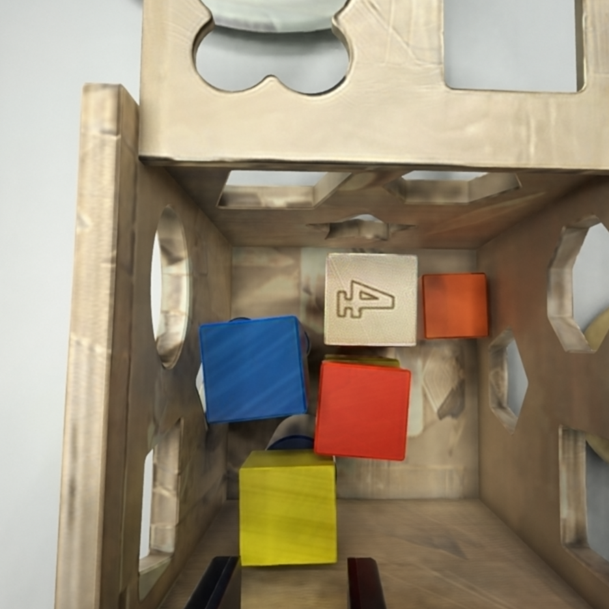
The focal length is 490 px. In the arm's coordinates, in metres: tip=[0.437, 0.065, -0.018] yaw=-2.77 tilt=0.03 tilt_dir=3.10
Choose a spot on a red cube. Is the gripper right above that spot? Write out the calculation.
Red cube: at (372, 394)
Going straight down, the gripper lands at: (302, 526)
Gap right in the picture ≈ 0.022 m
Gap up in the picture ≈ 0.041 m
Picture right, in the arm's axes = (cos(yaw), sin(yaw)) = (cos(-2.77), sin(-2.77)) = (-0.932, -0.363)
Picture up, in the arm's axes = (-sin(yaw), cos(yaw)) = (0.363, -0.932)
Move = gap right × picture right + gap up × picture up = 0.022 × (-0.932, -0.363) + 0.041 × (0.363, -0.932) = (-0.006, -0.046) m
Target = tip + move = (0.437, 0.065) + (-0.006, -0.046) = (0.431, 0.019) m
Distance to move = √((-0.006)² + (-0.046)²) = 0.046 m
Lined up (within 0.02 m)? 0.046 ≥ 0.02, so no
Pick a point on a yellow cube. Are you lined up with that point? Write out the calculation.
Yellow cube: at (299, 494)
Going straight down, the gripper lands at: (302, 526)
Gap right in the picture ≈ -0.001 m
Gap up in the picture ≈ 0.010 m
Picture right, in the arm's axes = (cos(yaw), sin(yaw)) = (cos(-2.77), sin(-2.77)) = (-0.932, -0.363)
Picture up, in the arm's axes = (-sin(yaw), cos(yaw)) = (0.363, -0.932)
Move = gap right × picture right + gap up × picture up = -0.001 × (-0.932, -0.363) + 0.010 × (0.363, -0.932) = (0.005, -0.009) m
Target = tip + move = (0.437, 0.065) + (0.005, -0.009) = (0.442, 0.056) m
Distance to move = √(0.005² + (-0.009)²) = 0.010 m
Lined up (within 0.02 m)? 0.010 < 0.02, so yes
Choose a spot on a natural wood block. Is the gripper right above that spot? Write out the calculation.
Natural wood block: at (363, 308)
Going straight down, the gripper lands at: (302, 526)
Gap right in the picture ≈ 0.019 m
Gap up in the picture ≈ 0.068 m
Picture right, in the arm's axes = (cos(yaw), sin(yaw)) = (cos(-2.77), sin(-2.77)) = (-0.932, -0.363)
Picture up, in the arm's axes = (-sin(yaw), cos(yaw)) = (0.363, -0.932)
Move = gap right × picture right + gap up × picture up = 0.019 × (-0.932, -0.363) + 0.068 × (0.363, -0.932) = (0.007, -0.070) m
Target = tip + move = (0.437, 0.065) + (0.007, -0.070) = (0.444, -0.005) m
Distance to move = √(0.007² + (-0.070)²) = 0.070 m
Lined up (within 0.02 m)? 0.070 ≥ 0.02, so no
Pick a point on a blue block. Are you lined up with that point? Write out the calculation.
Blue block: at (248, 359)
Going straight down, the gripper lands at: (302, 526)
Gap right in the picture ≈ -0.015 m
Gap up in the picture ≈ 0.052 m
Picture right, in the arm's axes = (cos(yaw), sin(yaw)) = (cos(-2.77), sin(-2.77)) = (-0.932, -0.363)
Picture up, in the arm's axes = (-sin(yaw), cos(yaw)) = (0.363, -0.932)
Move = gap right × picture right + gap up × picture up = -0.015 × (-0.932, -0.363) + 0.052 × (0.363, -0.932) = (0.033, -0.043) m
Target = tip + move = (0.437, 0.065) + (0.033, -0.043) = (0.470, 0.022) m
Distance to move = √(0.033² + (-0.043)²) = 0.054 m
Lined up (within 0.02 m)? 0.054 ≥ 0.02, so no
